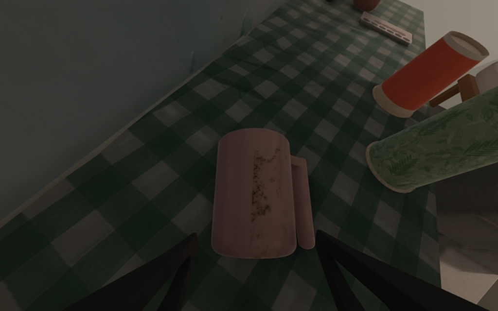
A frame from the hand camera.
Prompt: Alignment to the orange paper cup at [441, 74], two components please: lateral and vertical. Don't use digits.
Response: right: two hundred eighty-six millimetres / up: one hundred forty-nine millimetres

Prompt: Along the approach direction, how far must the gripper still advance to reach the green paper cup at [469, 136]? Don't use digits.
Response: fifty-one millimetres

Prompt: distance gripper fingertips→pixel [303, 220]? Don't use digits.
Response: seventy-one millimetres

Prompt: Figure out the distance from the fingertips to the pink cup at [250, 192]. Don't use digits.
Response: thirty-six millimetres

